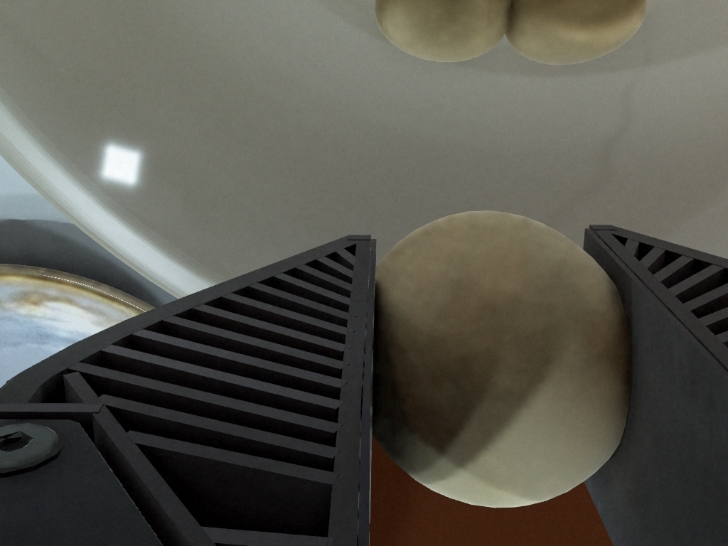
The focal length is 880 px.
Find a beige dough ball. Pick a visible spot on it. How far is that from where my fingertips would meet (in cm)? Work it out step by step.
Where the fingertips would meet: pixel (474, 343), depth ≈ 9.9 cm
Beige dough ball: pixel (491, 298), depth ≈ 7.4 cm
Ahead = object depth − fingertip depth = 7.4 − 9.9 = -2.5 cm
Right of the fingertips ≈ -0.2 cm
Down from the fingertips ≈ -0.6 cm
Distance = √(ahead² + right² + down²) = √((-2.5)² + (-0.2)² + (-0.6)²) = 2.6 cm
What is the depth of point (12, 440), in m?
0.051
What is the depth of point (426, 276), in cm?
7.7
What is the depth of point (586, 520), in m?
1.525
